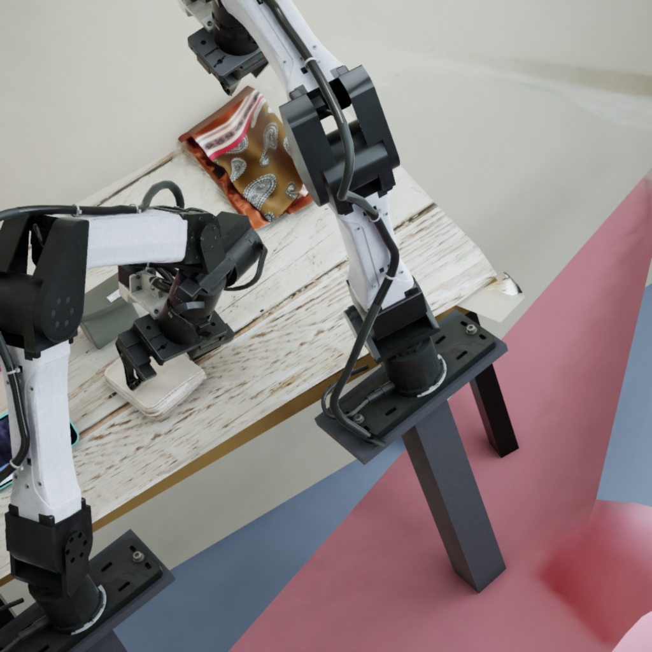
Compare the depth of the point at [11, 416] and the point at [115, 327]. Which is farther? I'd go with the point at [115, 327].
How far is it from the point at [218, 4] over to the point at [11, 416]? Approximately 1.6 feet.
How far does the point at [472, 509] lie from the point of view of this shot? The camera is 6.5 feet from the point at [472, 509].
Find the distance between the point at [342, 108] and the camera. The depth is 5.1 feet.
